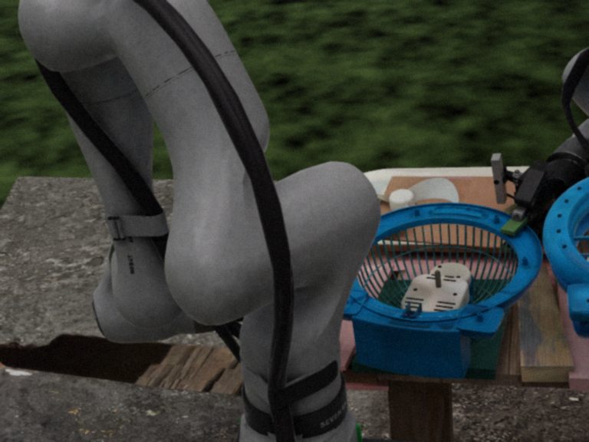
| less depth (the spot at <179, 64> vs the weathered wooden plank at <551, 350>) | the spot at <179, 64> |
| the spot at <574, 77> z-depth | 1.70 m |
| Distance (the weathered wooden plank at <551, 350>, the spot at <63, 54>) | 0.79 m |
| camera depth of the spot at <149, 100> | 1.21 m |
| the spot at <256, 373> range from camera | 1.27 m |
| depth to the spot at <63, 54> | 1.24 m |
